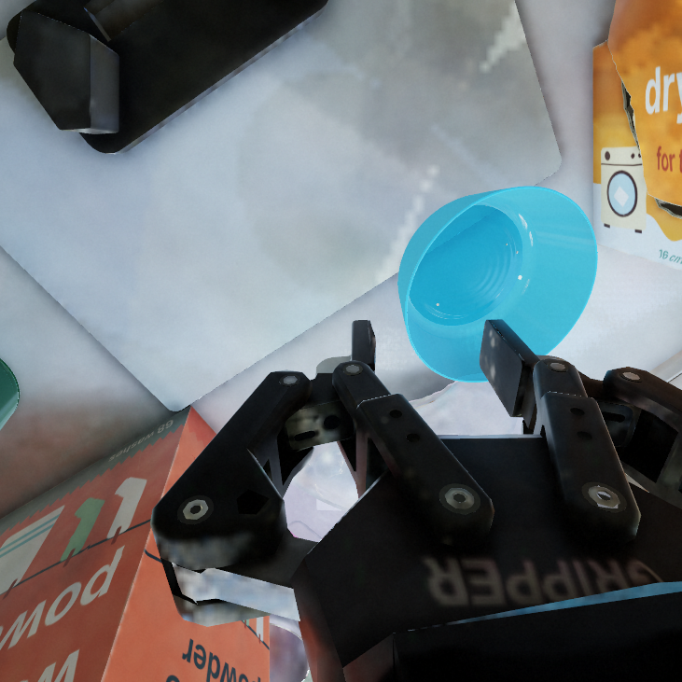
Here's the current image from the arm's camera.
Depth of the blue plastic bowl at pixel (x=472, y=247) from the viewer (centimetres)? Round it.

About 27 cm.

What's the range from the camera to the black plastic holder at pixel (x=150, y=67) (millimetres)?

About 191 mm.

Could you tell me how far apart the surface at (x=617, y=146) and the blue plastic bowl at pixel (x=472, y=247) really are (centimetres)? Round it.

About 10 cm.

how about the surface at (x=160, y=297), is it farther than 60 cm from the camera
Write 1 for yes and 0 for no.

0

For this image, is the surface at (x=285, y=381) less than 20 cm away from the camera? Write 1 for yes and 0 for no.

1

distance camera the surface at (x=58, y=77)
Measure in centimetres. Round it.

About 16 cm.

